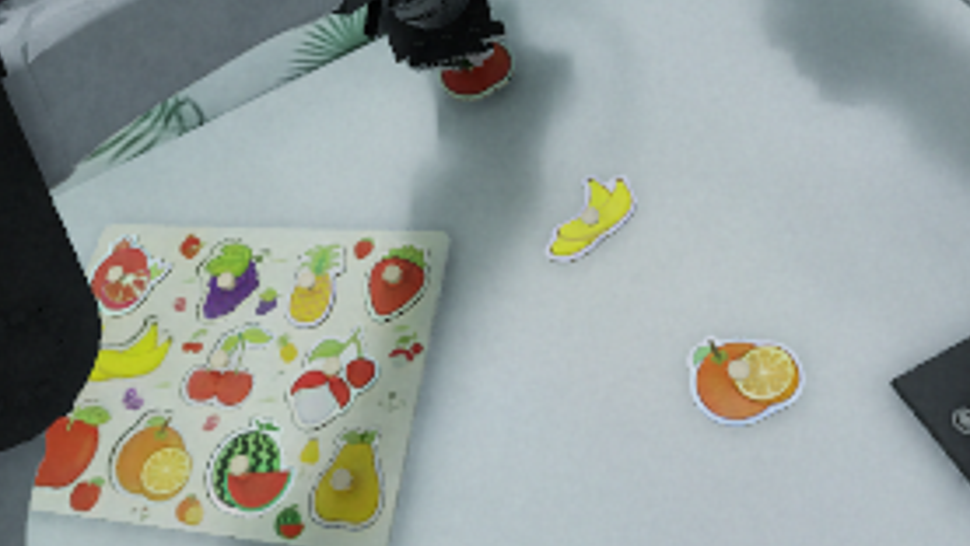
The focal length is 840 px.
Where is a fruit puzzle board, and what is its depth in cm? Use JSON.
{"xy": [173, 442], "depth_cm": 57.2}
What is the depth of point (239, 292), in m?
0.62
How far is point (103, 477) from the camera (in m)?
0.57
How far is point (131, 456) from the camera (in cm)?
57.4
